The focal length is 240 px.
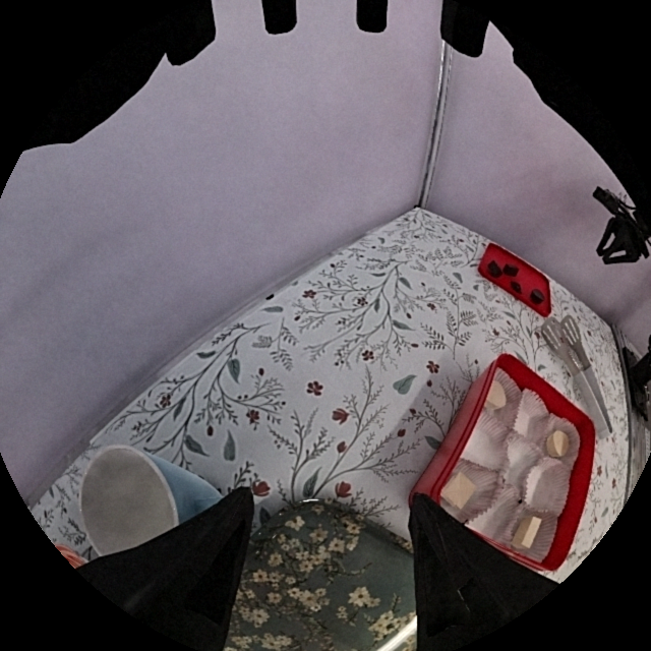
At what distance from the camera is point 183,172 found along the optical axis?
0.174 m

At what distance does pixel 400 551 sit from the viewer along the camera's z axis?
133 millimetres

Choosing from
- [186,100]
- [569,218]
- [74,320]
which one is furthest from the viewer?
[569,218]

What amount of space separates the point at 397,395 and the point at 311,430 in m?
0.098

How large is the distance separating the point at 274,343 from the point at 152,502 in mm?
222

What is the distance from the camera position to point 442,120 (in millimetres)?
429

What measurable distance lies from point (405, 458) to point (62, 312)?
14.39 inches

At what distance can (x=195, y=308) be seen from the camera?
28.0 centimetres

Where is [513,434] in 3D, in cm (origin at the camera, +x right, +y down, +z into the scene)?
(20.0, 11.7, 18.3)

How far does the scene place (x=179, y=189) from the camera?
18.2cm

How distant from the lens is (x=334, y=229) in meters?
0.422

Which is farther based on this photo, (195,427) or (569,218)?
(569,218)

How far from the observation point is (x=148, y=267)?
0.652 feet

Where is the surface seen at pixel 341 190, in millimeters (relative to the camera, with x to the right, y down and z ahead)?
(27, -234, 373)

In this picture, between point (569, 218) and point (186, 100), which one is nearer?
point (186, 100)

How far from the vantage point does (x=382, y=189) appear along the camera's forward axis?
1.538 ft
